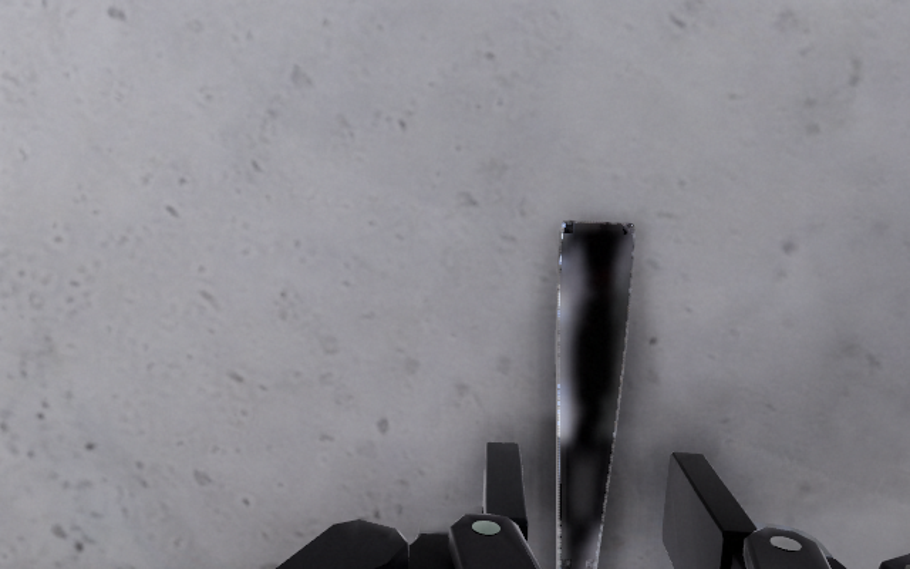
The spot at pixel 843,204 sideways from the fingers: how far in centimeters? right by 5.3
Is the gripper currently to the right of the spot at pixel 285,464, so that it must move left? yes
The spot at pixel 610,527: offset from the fingertips, in the hand frame in centimeters? right by 0.6, then down by 1.2, then forward by 0.6
